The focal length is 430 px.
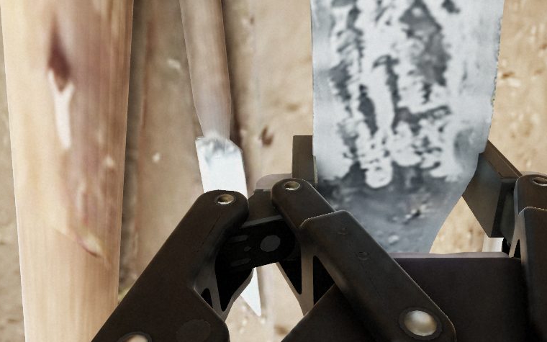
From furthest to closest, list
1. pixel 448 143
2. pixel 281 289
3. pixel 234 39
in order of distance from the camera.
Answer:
1. pixel 281 289
2. pixel 234 39
3. pixel 448 143

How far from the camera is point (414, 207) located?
0.15 metres

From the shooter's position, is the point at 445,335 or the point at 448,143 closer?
the point at 445,335

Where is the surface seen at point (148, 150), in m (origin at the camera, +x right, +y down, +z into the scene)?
(-0.089, -0.015, 0.314)

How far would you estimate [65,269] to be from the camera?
0.28 meters

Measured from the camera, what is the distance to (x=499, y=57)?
0.29m

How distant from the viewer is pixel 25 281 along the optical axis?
0.967ft

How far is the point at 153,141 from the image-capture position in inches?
12.25

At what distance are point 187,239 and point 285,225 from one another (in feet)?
0.09

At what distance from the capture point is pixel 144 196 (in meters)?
0.33

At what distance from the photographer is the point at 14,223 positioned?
1.135 feet

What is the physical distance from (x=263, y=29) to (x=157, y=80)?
80 millimetres

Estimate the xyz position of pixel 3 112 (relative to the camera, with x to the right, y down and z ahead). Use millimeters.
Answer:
(-184, -40, 303)

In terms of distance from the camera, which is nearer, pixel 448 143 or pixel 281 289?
pixel 448 143

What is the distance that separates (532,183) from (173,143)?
245 mm

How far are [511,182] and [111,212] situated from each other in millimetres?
238

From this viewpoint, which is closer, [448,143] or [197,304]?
[197,304]

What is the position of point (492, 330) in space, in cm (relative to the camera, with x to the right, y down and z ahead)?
(4.0, 2.9, 7.8)

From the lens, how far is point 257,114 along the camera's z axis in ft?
1.00

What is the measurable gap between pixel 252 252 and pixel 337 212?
31mm

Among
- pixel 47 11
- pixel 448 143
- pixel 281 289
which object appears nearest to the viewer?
pixel 448 143

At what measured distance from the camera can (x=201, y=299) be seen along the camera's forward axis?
8.7 centimetres

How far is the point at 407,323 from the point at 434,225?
0.09 meters
